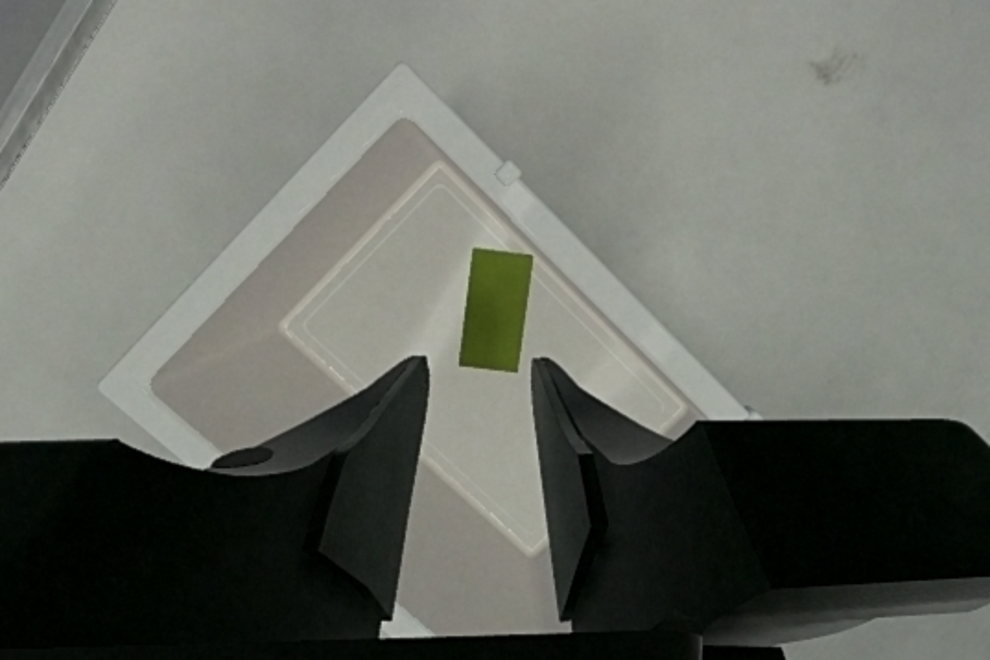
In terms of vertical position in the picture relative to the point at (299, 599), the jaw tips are further up.
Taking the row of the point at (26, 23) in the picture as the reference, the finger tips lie below it.
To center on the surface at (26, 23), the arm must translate left.
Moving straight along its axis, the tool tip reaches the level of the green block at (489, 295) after 5 cm.
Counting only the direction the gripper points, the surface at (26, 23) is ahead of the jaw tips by 19 cm.
